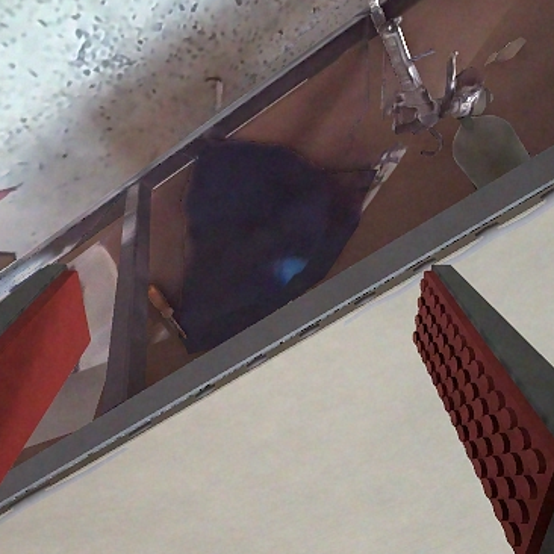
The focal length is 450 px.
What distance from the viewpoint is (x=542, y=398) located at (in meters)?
0.07

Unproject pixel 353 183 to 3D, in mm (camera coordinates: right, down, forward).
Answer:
(126, -155, 725)

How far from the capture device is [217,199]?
0.69m

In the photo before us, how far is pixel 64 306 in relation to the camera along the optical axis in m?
0.10

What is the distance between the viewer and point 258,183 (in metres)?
0.68

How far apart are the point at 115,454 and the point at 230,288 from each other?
0.47 m

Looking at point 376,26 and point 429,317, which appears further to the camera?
point 376,26

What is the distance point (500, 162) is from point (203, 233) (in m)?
0.46

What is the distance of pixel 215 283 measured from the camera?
793mm

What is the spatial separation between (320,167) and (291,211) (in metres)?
0.09

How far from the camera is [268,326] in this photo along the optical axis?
1.082 ft

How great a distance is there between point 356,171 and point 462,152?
6.27 inches

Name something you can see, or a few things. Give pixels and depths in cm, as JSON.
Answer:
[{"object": "dark blue cloth", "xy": [255, 224], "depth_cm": 72.6}]

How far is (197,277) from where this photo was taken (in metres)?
0.78

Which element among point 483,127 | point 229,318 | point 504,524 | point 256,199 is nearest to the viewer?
point 504,524

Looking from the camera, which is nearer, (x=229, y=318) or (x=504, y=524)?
(x=504, y=524)

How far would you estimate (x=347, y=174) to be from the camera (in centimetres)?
71.1

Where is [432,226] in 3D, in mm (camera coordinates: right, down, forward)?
(106, -35, 303)
